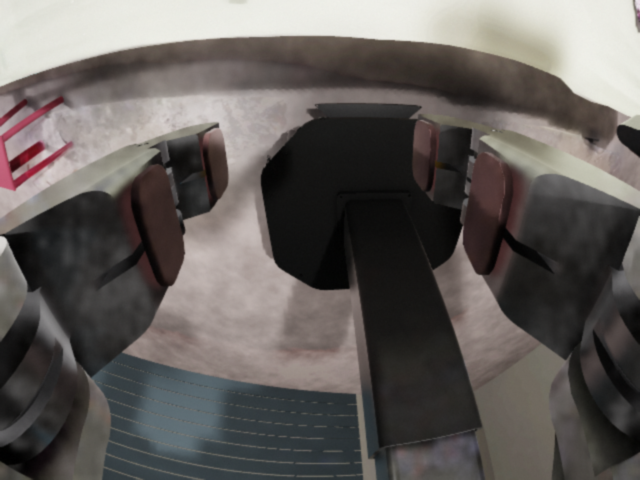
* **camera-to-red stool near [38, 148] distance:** 70.9 cm
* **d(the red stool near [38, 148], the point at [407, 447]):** 137.3 cm
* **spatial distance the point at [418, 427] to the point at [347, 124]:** 53.6 cm
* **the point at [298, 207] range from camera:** 69.1 cm
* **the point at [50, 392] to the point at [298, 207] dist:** 67.3 cm
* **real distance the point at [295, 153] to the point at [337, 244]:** 26.5 cm
